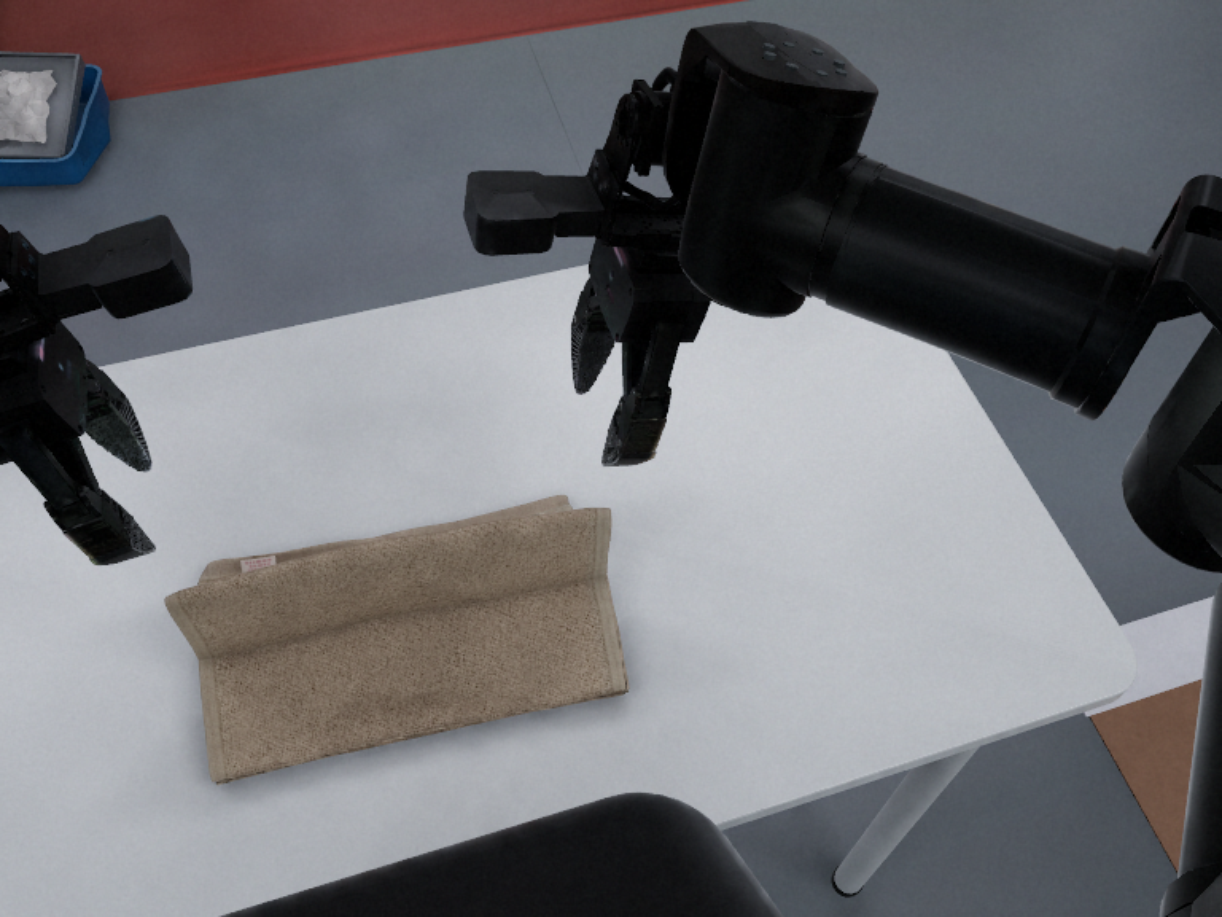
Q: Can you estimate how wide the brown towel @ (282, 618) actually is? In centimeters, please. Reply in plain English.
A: I'd say 16.7 cm.
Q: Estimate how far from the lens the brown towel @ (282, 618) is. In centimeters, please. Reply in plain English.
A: Looks like 90.3 cm.
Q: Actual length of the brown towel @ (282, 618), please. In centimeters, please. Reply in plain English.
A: around 33.3 cm
